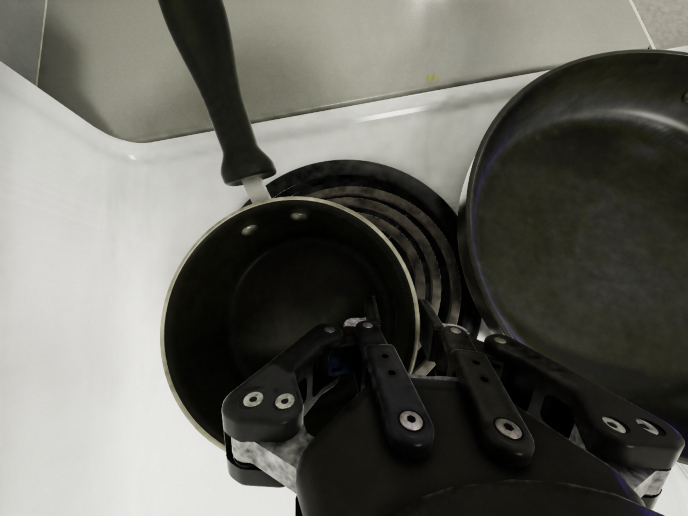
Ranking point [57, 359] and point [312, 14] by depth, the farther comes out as point [312, 14].
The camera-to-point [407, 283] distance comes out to fourteen centimetres.
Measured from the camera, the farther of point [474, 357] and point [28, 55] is point [28, 55].
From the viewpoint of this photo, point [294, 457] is seven centimetres away.
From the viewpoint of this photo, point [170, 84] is twenty-six centimetres away.
